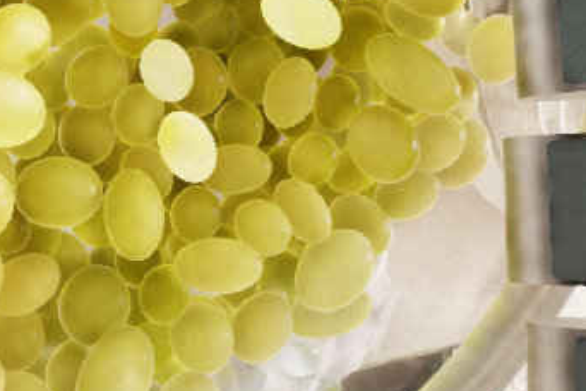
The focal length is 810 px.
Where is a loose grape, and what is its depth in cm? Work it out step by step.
Position in the image: (336, 263)
Edges: (303, 301), (366, 238)
Span in the image = √((366 − 303)² + (301 − 238)²) = 89 px
Actual span ≈ 2.6 cm
Depth = focal length × actual span ÷ span in the image = 810 × 2.6 ÷ 89 = 23.7 cm
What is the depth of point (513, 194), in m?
0.136
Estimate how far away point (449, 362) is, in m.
0.251
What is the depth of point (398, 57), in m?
0.226
